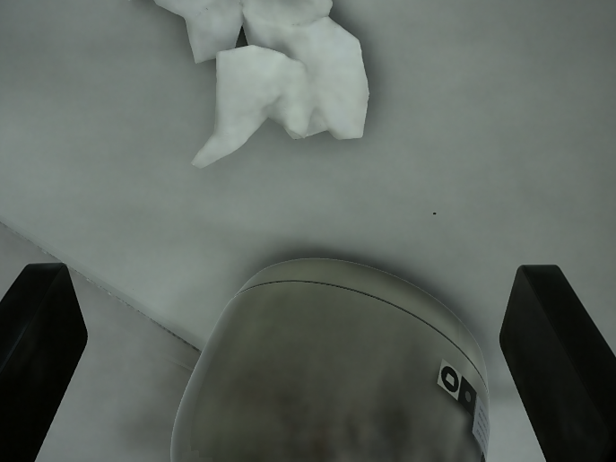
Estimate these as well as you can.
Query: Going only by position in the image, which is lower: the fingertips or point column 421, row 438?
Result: point column 421, row 438
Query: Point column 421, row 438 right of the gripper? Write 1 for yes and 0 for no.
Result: 1
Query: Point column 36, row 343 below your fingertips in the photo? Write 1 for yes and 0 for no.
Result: 1
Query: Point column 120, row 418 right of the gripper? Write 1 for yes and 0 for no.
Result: 0
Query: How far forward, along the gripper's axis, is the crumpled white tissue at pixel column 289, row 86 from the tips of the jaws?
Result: approx. 9.2 cm
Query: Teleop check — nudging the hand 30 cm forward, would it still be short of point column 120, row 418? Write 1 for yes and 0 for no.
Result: 0
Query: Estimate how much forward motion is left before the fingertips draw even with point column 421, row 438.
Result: approx. 4.7 cm
